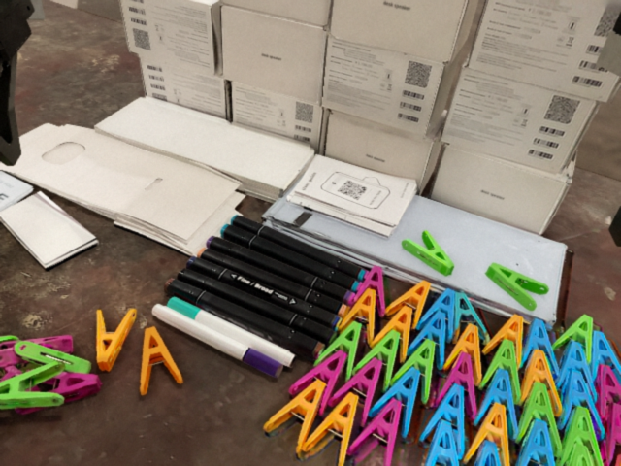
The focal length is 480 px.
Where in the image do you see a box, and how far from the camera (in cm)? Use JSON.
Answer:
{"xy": [379, 73], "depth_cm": 49.0}

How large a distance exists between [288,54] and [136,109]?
0.235 m

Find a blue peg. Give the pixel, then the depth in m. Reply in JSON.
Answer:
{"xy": [402, 382], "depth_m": 0.379}

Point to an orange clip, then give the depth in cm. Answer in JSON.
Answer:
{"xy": [126, 324], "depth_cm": 40.2}

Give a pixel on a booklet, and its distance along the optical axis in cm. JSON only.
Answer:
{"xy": [350, 188], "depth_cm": 54.0}

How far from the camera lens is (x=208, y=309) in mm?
421

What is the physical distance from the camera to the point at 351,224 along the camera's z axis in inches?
19.85

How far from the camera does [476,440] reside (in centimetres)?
35.0

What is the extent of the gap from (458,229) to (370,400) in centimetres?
23.3

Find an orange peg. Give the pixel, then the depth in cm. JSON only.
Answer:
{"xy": [473, 330], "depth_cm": 42.3}

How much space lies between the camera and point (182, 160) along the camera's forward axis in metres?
0.574

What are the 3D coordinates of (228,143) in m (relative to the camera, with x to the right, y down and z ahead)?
(-0.102, -0.111, 0.596)

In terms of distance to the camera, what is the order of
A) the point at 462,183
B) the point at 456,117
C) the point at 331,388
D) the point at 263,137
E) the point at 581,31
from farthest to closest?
the point at 263,137, the point at 462,183, the point at 456,117, the point at 581,31, the point at 331,388

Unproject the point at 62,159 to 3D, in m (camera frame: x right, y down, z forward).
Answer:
(-0.292, -0.086, 0.566)

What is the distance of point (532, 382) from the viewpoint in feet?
1.278

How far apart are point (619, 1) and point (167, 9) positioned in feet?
1.472

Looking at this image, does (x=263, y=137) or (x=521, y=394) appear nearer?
(x=521, y=394)

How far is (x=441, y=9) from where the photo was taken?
0.427 metres

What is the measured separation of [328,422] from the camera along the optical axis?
0.351 meters

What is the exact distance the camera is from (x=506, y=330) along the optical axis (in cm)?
42.6

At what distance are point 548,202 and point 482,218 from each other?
70 mm

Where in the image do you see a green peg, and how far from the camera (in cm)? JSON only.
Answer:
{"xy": [507, 359], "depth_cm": 40.4}

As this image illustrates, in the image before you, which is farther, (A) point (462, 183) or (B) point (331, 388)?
(A) point (462, 183)
